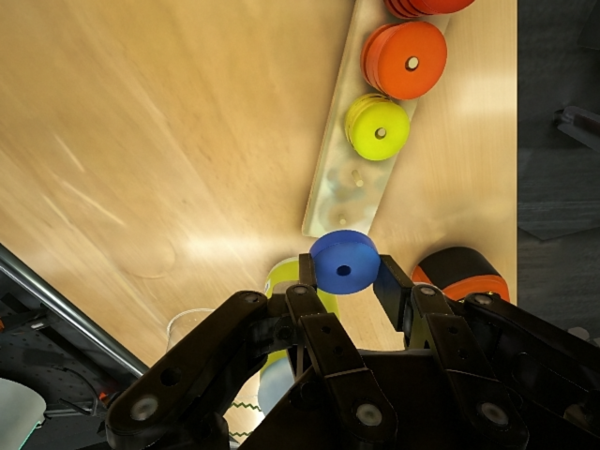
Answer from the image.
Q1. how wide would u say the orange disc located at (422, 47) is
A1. About 3.8 centimetres.

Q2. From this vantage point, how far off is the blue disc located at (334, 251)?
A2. About 14.5 centimetres.

